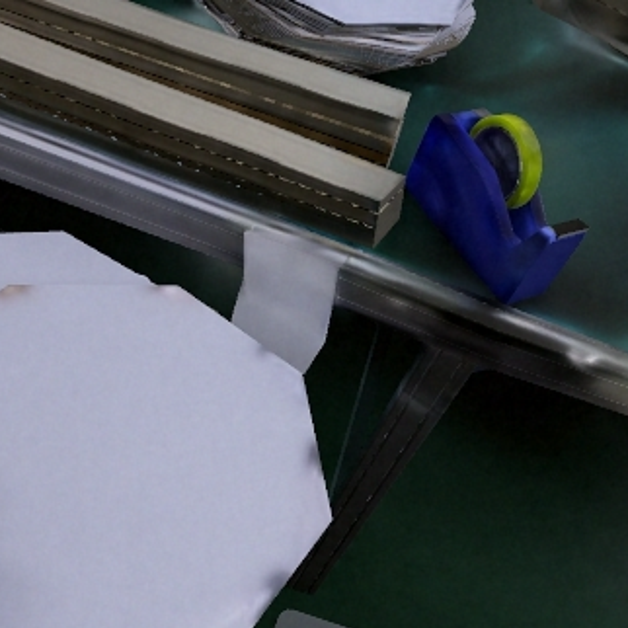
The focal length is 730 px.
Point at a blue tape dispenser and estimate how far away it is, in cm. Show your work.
Pixel: (511, 240)
Opposite edges: (436, 115), (556, 274)
Apparent span = sqrt((556 - 436)**2 + (274 - 115)**2) = 199 px
True span ~ 21.0 cm
Distance from the camera = focal length * true span / apparent span = 730 * 21.0 / 199 = 77.0 cm
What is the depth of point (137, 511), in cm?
57.5
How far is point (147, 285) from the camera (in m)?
0.70
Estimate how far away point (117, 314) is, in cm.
67.1
